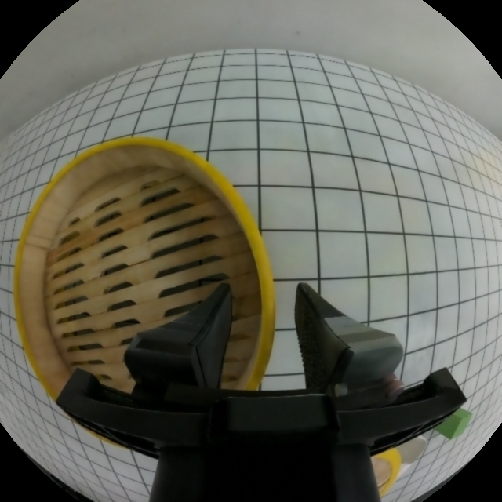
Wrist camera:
left/right shift for the spot at (89, 206) (inches; positive means right): -5.9
fingertip-to-bamboo steamer basket at pixel (241, 255) displacement (inches; use signs: + is right and up and forward): -0.5, +0.6, +1.0
the spot at (100, 226) along-axis offset from the fingertips (inches): 1.3
measured fingertip distance to the spot at (89, 209) (inches): 6.4
EE-frame vertical error the spot at (100, 226) (inches; positive means up): +1.4
EE vertical move in image to aim at the spot at (89, 206): up
the spot at (89, 206) depth along approach from fingertips (inches): 1.7
lateral move to align with the spot at (100, 226) (inches; count right as positive): -5.1
